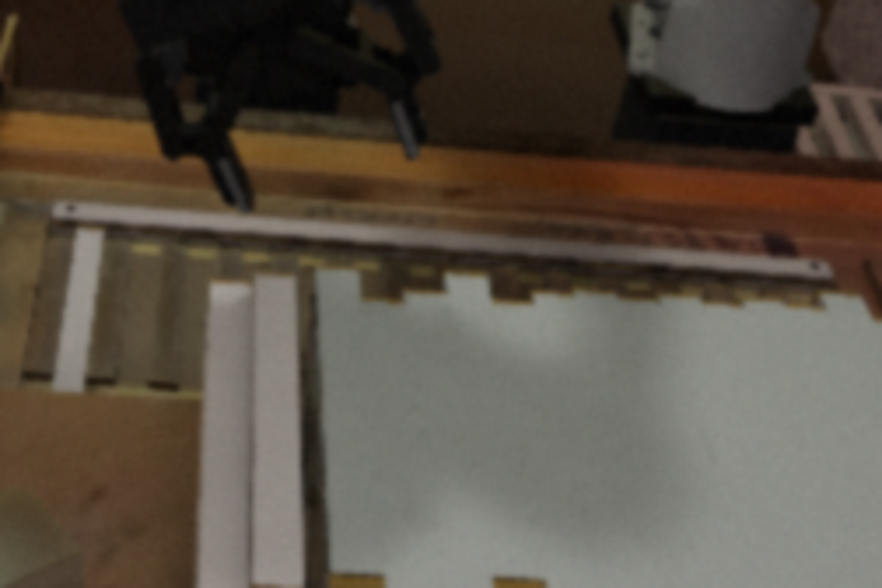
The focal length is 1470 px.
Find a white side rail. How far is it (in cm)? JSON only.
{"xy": [561, 260], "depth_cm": 125.8}
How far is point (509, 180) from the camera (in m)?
1.283
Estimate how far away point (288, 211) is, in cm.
126.4
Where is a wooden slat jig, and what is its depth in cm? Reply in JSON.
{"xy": [22, 264], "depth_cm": 117.6}
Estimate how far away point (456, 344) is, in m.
0.776
